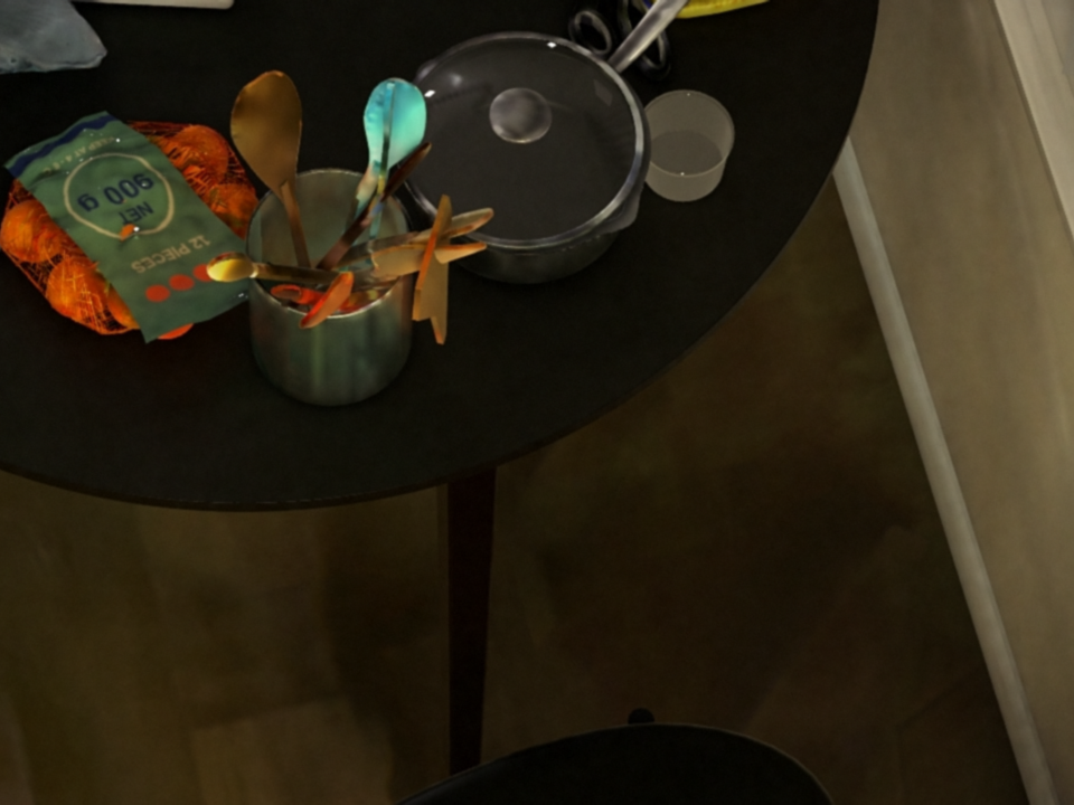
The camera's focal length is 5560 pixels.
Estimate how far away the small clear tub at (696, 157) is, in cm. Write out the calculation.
Real size: about 9.1 cm
Edges: (688, 90), (690, 201)
Size in the image = sqrt((690 - 688)^2 + (201 - 90)^2) = 111 px
Depth = focal length * real size / size in the image = 5560 * 9.1 / 111 = 455.8 cm
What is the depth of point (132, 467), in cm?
447.0
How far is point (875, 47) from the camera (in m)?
5.17
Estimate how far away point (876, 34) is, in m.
5.15
